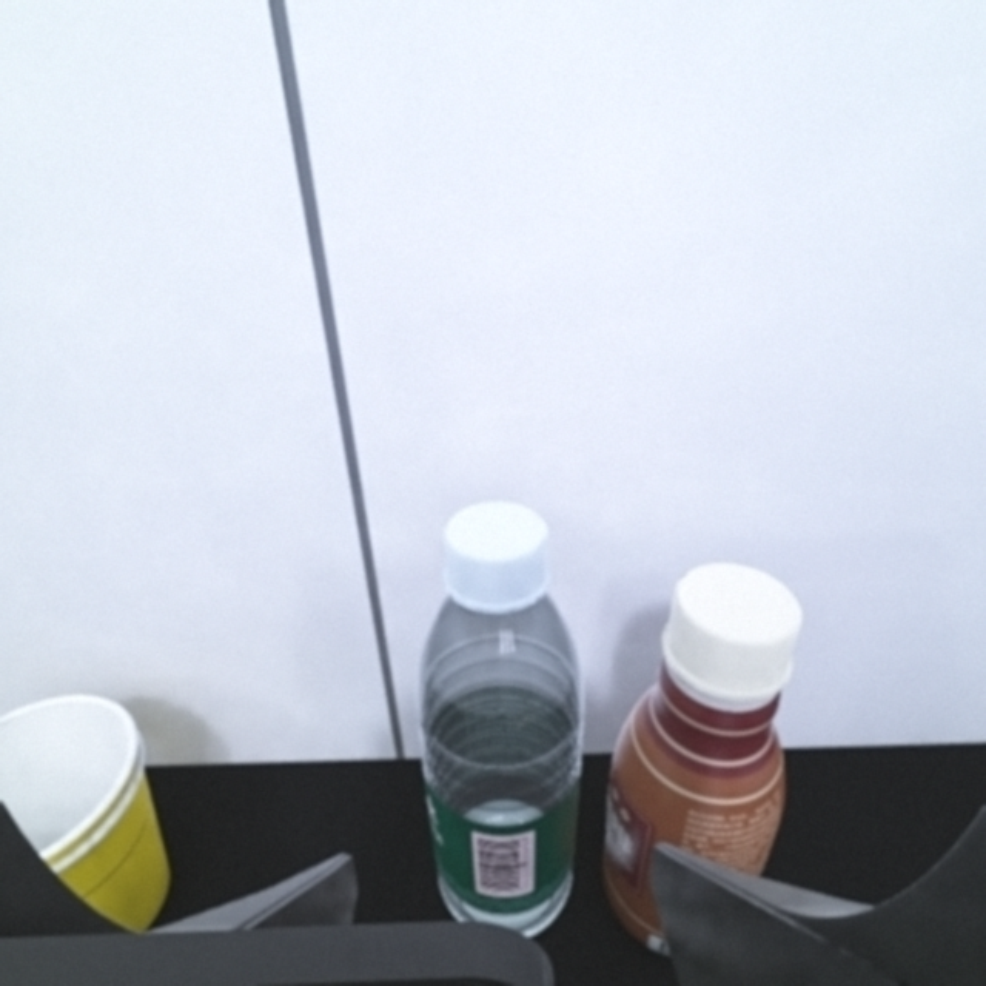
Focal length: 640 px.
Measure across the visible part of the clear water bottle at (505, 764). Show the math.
Actual size: about 5.4 cm
Edges: (422, 764), (580, 764)
Size in the image = 580 - 422 = 158 px
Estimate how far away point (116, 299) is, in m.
0.207
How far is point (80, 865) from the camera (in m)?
0.220
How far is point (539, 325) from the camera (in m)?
0.213
